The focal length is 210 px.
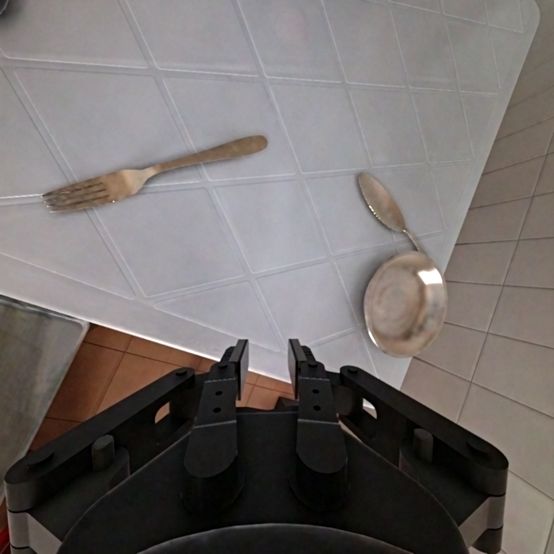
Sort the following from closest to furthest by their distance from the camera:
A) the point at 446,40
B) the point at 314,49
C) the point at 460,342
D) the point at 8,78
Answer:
the point at 8,78 → the point at 314,49 → the point at 446,40 → the point at 460,342

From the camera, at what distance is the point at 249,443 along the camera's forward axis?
63 mm

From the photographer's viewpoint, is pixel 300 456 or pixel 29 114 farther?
pixel 29 114

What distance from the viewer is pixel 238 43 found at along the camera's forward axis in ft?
0.76

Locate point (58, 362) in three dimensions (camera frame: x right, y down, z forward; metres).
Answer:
(-0.204, 0.080, 0.199)

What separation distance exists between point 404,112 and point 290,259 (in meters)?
0.28

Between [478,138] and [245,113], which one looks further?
[478,138]

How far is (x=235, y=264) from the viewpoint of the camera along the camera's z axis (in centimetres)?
24.6

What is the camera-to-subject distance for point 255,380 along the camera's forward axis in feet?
3.53

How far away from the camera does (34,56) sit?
0.18 m

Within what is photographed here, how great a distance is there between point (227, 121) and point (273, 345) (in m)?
0.26

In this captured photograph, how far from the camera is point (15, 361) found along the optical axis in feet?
0.62

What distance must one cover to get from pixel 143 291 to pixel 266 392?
106.3 centimetres

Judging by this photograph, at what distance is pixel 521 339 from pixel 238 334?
3.442 ft

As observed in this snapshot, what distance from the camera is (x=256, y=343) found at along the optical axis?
26.0 cm

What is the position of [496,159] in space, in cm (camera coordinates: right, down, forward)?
(111.9, -60.0, 108.6)

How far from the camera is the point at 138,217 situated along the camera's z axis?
0.21m
